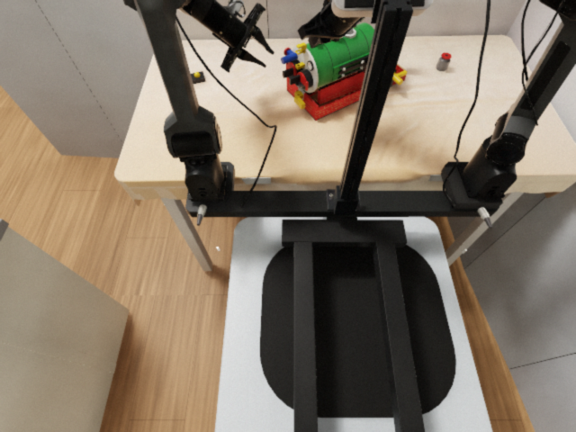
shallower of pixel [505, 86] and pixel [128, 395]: pixel [505, 86]
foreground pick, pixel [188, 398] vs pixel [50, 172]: pixel [188, 398]
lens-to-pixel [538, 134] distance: 90.4 cm
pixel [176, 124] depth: 60.1 cm
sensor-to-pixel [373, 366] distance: 70.8 cm
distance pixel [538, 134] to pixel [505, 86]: 19.7 cm
